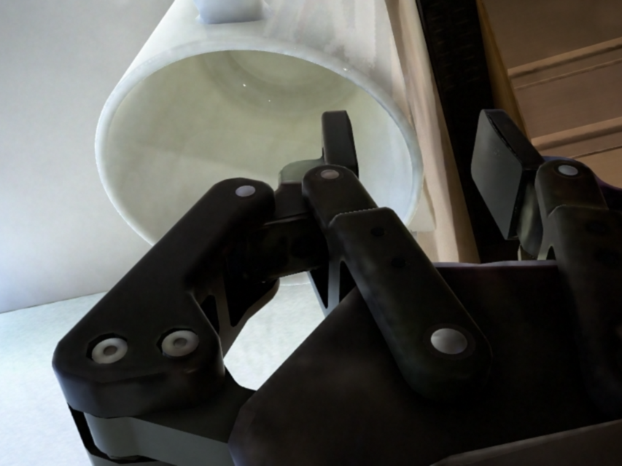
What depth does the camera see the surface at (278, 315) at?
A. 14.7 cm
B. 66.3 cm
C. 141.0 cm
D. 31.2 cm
D.
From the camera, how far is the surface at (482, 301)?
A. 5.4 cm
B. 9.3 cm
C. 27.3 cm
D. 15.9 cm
B.
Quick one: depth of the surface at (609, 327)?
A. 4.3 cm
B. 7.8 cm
B.
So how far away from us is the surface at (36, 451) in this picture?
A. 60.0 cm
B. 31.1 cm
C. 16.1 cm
B.
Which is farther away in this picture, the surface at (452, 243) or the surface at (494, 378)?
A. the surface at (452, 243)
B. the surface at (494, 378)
A.
